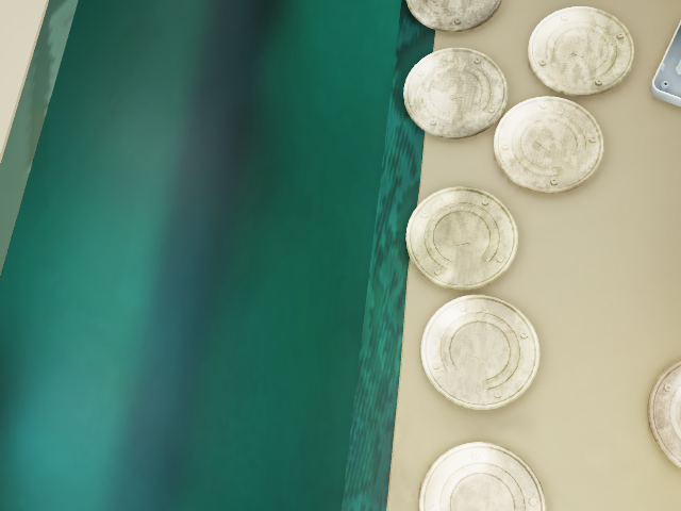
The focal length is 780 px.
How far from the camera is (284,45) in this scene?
3.067 ft

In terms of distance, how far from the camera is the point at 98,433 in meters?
0.798

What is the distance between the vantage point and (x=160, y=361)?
817 mm

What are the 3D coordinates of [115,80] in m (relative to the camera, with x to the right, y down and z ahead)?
(-0.274, -0.213, 0.946)

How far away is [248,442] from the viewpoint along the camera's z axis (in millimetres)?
777

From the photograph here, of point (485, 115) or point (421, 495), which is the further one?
point (485, 115)

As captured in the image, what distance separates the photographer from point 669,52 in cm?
85.9

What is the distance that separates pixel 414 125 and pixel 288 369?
30.6 centimetres

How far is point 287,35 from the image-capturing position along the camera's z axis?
93.9 centimetres

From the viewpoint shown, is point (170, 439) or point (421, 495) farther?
point (170, 439)

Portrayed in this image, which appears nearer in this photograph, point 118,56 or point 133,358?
point 133,358

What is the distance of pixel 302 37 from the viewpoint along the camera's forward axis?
3.069ft

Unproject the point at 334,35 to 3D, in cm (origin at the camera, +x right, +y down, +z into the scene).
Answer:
(-0.7, -26.3, 93.1)

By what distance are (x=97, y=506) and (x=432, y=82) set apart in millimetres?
572

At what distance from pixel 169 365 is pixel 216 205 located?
0.606 ft

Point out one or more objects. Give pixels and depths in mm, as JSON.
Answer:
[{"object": "off-white disc", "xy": [443, 106], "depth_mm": 863}]

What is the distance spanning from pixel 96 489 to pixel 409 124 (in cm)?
50.8

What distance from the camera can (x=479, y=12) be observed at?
90.0 centimetres
